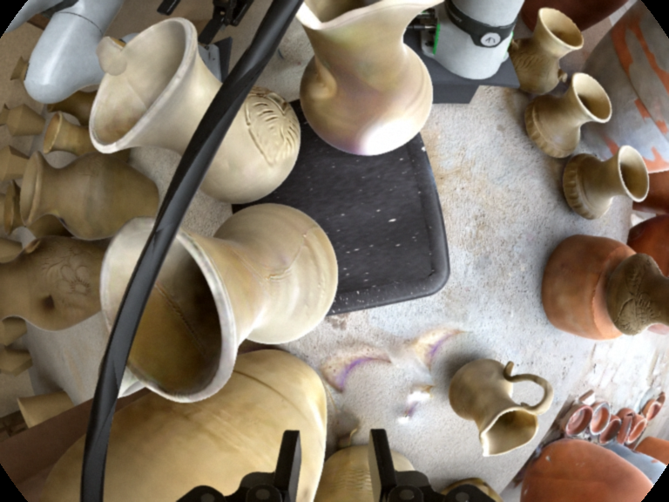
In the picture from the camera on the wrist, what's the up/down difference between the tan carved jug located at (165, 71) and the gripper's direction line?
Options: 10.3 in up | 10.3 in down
10.3 in up
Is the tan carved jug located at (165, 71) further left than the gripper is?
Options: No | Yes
Yes
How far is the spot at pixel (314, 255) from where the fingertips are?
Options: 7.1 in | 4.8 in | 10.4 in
7.1 in
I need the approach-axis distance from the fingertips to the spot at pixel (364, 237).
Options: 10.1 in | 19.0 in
10.1 in
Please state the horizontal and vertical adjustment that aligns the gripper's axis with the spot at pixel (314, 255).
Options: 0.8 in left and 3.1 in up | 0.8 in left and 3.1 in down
0.8 in left and 3.1 in up
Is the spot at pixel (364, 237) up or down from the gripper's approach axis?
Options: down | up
up
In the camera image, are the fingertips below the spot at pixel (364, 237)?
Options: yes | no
yes
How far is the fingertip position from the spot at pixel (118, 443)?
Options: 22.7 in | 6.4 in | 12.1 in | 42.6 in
12.1 in
